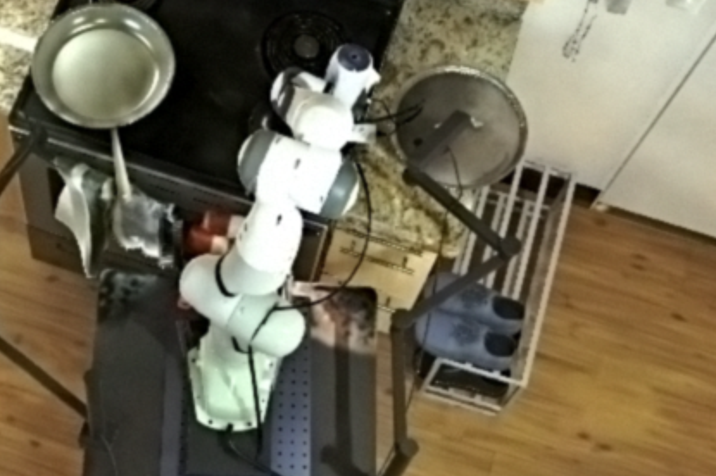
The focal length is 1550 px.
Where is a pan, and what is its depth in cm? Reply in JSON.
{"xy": [76, 83], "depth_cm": 350.0}
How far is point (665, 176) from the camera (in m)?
4.12
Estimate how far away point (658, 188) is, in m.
4.20
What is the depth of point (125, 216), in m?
3.52
